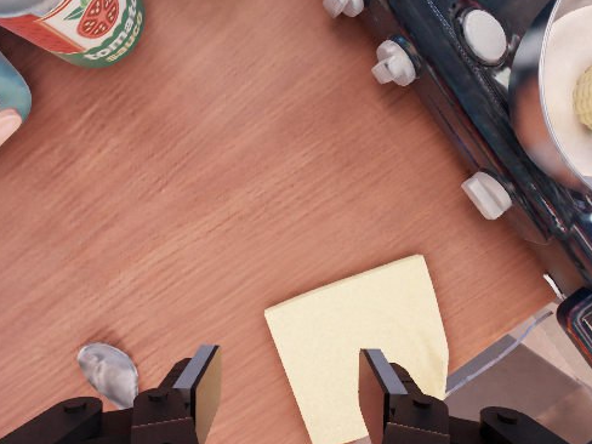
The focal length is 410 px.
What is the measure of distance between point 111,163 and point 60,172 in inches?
1.28

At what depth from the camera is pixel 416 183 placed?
0.845ft

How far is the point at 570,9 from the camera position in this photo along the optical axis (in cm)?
19.9

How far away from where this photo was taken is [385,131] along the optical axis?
0.25 metres

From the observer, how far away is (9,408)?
0.27m

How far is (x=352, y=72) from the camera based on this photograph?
248 millimetres

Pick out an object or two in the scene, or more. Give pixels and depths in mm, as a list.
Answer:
- tomato sauce can (96, 30): 200 mm
- spoon (106, 363): 263 mm

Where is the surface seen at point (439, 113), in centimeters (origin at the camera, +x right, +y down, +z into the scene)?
(8.2, -6.2, 23.4)

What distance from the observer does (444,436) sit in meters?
0.08

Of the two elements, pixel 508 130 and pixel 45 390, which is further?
pixel 45 390

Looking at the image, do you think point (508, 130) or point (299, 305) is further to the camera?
point (299, 305)

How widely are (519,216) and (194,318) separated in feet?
0.68

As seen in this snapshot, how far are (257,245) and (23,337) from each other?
0.541ft

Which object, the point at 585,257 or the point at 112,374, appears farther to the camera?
the point at 112,374

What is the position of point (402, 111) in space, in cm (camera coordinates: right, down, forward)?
(6.5, -6.9, 25.2)

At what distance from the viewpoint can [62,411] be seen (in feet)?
0.31

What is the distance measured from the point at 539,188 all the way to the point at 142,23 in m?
0.24

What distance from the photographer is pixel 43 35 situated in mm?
185
